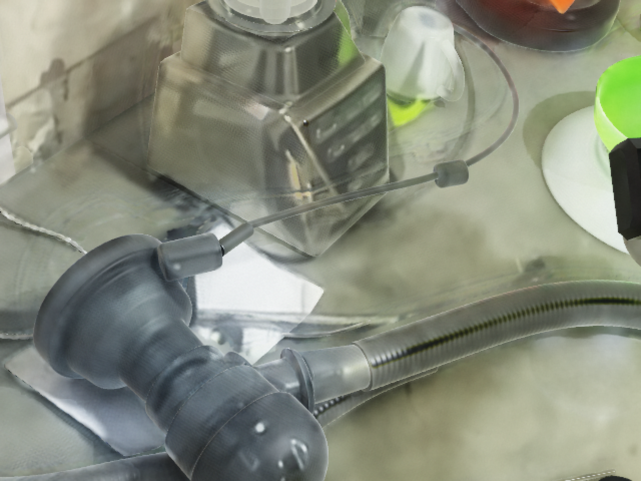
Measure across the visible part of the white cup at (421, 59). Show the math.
True span: about 8.9 cm
Opposite edges: (419, 6), (423, 100)
Span in pixels = sqrt((423 - 419)^2 + (100 - 6)^2) = 94 px
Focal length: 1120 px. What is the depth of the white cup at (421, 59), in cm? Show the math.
Depth = focal length * true span / span in pixels = 1120 * 8.9 / 94 = 106.0 cm
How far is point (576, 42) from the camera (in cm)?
115.2
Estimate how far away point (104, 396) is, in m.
0.786
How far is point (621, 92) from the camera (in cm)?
103.2
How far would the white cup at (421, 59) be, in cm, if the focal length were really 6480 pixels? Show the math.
Depth = focal length * true span / span in pixels = 6480 * 8.9 / 94 = 613.5 cm
